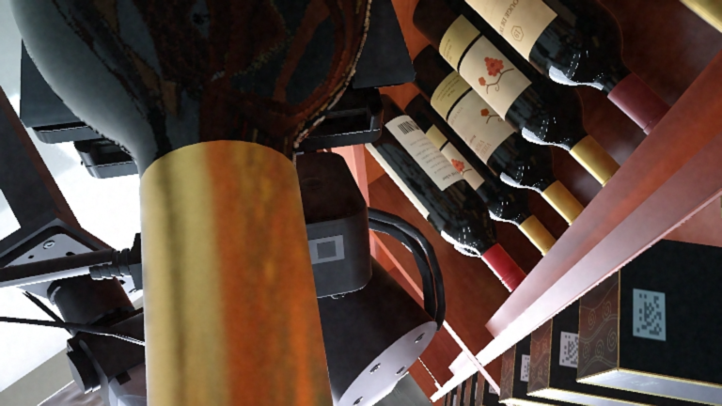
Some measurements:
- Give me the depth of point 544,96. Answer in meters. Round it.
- around 0.57 m
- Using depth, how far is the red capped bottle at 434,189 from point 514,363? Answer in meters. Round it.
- around 0.26 m
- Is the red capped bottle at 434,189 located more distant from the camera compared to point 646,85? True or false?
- true
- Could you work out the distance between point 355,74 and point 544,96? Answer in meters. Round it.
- around 0.44 m
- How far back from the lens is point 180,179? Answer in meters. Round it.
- around 0.08 m
